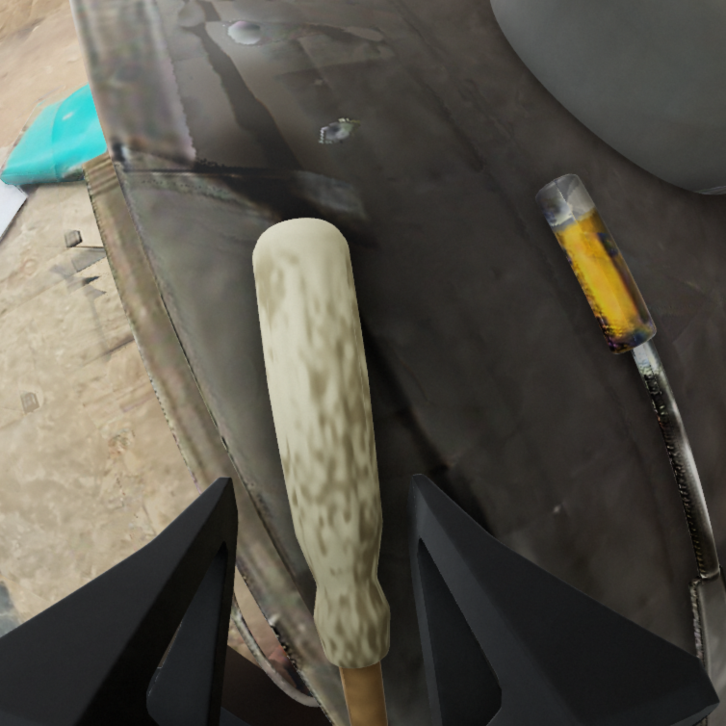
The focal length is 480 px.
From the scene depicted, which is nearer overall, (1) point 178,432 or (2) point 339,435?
(2) point 339,435

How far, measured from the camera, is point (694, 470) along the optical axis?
0.114m

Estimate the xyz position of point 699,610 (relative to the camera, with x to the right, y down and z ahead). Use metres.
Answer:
(0.108, 0.080, 0.111)

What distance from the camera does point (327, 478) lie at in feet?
0.298

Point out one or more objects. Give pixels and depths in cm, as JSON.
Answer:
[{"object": "yellow handled scraper", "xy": [631, 314], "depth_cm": 11.4}]

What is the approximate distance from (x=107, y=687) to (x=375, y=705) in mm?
73

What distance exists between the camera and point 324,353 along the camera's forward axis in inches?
3.69

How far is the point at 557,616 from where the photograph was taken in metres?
0.051

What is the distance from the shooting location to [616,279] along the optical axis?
0.376ft

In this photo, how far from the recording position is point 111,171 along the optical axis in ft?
0.475

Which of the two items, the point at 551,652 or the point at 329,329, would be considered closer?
the point at 551,652

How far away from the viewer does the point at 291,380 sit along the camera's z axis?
0.308ft

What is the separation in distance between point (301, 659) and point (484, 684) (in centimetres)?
7.4

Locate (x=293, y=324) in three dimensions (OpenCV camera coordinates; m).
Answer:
(-0.014, -0.008, 0.094)

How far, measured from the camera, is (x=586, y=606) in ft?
0.171

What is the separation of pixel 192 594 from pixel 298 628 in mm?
78

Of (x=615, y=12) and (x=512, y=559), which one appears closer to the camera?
(x=512, y=559)

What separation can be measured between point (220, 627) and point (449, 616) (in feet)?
0.153
